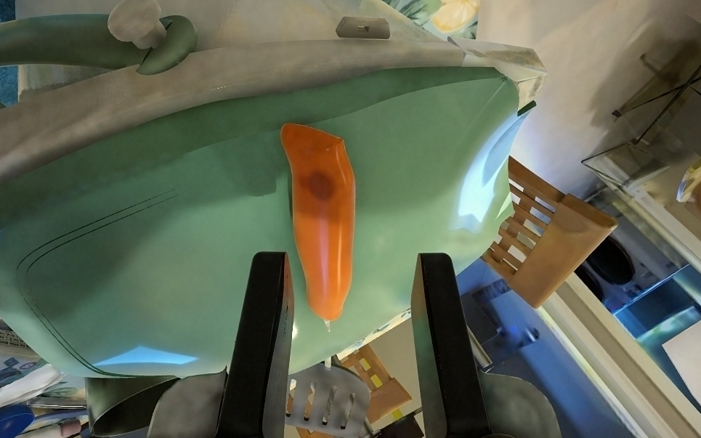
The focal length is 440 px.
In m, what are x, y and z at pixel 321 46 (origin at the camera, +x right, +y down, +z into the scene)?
(-0.008, -0.047, 0.120)

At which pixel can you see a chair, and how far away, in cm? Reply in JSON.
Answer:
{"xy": [565, 238], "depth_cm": 82.5}

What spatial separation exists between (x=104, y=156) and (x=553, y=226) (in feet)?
2.74

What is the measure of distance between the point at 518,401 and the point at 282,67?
93 millimetres

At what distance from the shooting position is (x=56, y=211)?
11.2 cm

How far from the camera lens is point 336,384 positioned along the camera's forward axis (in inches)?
11.74

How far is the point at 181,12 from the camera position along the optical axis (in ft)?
0.49

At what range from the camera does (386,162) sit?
14.1 centimetres

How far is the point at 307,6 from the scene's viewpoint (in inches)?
6.01

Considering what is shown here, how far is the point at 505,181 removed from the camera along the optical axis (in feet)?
0.80

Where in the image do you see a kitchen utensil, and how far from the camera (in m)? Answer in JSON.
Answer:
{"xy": [330, 244], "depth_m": 0.121}

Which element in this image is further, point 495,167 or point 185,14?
point 495,167

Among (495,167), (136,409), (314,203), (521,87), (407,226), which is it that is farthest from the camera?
(136,409)

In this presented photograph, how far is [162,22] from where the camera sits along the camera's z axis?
11.9cm

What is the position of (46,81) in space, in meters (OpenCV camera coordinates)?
(-0.105, -0.048, 0.151)

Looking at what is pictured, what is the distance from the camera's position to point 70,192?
0.11 meters

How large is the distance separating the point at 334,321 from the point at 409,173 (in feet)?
0.27

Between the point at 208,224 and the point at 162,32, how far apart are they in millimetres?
53

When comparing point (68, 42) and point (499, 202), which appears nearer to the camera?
point (68, 42)
